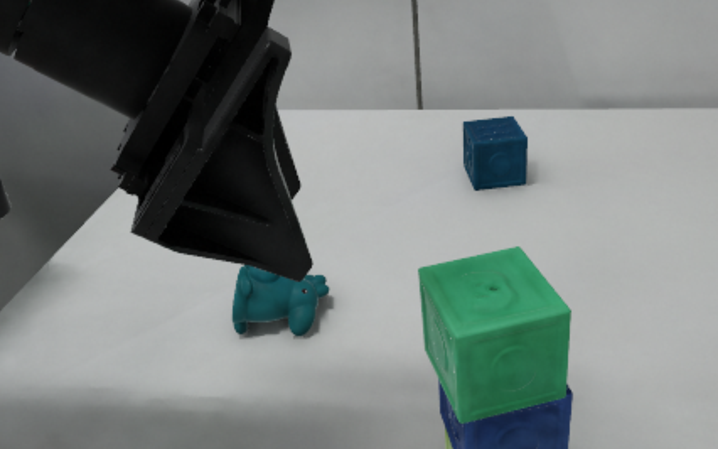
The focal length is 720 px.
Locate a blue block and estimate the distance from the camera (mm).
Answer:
(496, 159), 706 mm

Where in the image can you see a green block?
[491,316]

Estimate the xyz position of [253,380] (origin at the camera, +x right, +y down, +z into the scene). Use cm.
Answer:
(-7.6, 11.3, 52.4)

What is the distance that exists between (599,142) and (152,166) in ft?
1.96

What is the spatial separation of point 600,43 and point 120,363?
0.62 metres

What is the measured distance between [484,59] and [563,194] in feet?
0.78

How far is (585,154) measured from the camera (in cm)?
77.0

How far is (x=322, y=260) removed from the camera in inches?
25.39

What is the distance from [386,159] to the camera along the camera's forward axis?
802 millimetres

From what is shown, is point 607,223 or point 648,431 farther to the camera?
point 607,223

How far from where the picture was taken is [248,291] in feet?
1.79

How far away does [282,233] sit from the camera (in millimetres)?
328

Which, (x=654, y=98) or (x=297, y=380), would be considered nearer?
(x=297, y=380)

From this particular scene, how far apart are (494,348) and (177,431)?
267mm

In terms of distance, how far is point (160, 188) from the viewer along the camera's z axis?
0.936 feet

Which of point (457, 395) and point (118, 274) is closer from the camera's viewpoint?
point (457, 395)

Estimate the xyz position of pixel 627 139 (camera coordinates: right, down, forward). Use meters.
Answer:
(0.297, -0.094, 0.791)

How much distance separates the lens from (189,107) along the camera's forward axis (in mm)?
309

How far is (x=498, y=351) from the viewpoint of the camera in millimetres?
315
